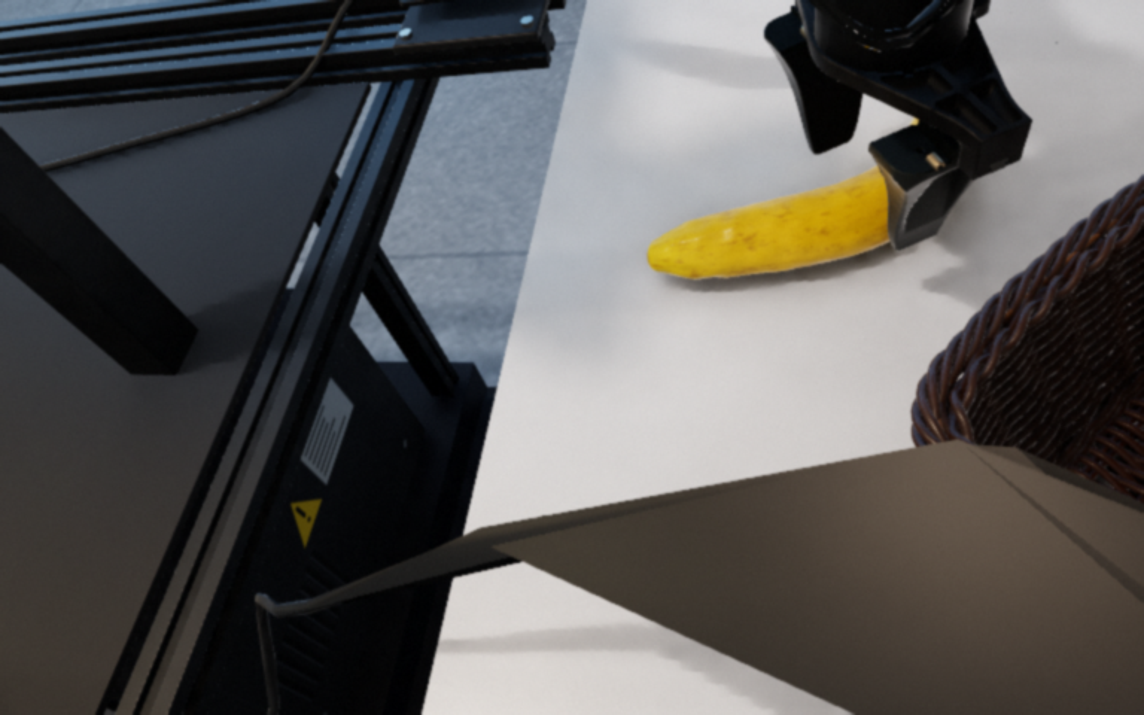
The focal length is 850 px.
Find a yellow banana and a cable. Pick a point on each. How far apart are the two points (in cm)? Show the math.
Yellow banana: pixel (764, 231), depth ≈ 41.0 cm
Cable: pixel (237, 112), depth ≈ 66.6 cm
Gap across the image ≈ 37.9 cm
Depth gap = 66.6 - 41.0 = 25.6 cm
Total distance = sqrt(gap across the image^2 + depth gap^2) = sqrt(37.9^2 + 25.6^2) = 45.7 cm
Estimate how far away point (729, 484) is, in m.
0.24
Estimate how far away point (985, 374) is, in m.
0.28
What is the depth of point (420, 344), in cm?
96.9
